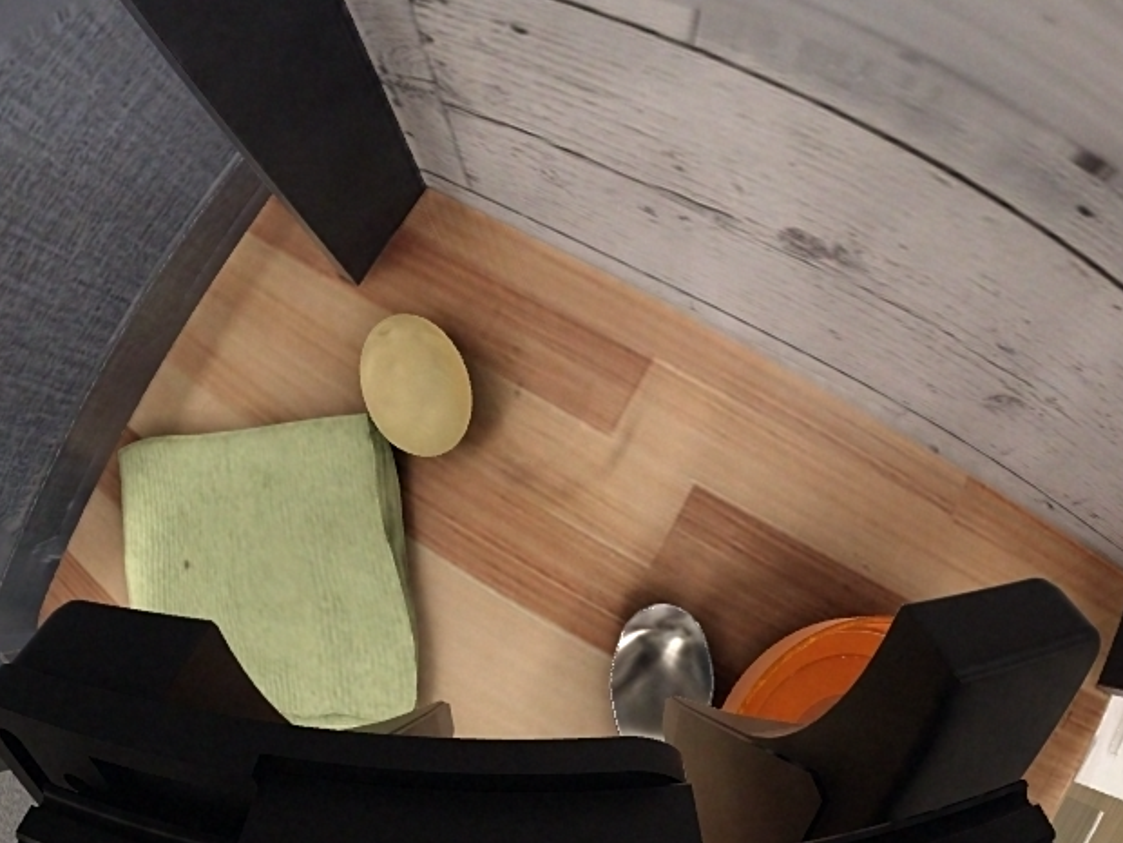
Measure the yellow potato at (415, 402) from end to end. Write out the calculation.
True span ≈ 4.2 cm
Opposite edges: (415, 315), (415, 454)
Apparent span = 454 - 315 = 139 px
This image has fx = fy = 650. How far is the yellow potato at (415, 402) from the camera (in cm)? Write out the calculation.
Distance = focal length · true span / apparent span = 650 · 4.2 / 139 = 19.6 cm
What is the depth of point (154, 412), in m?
0.221
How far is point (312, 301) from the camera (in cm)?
22.7
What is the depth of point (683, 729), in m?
0.122
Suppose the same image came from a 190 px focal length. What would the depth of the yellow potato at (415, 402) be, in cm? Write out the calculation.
Distance = focal length · true span / apparent span = 190 · 4.2 / 139 = 5.7 cm
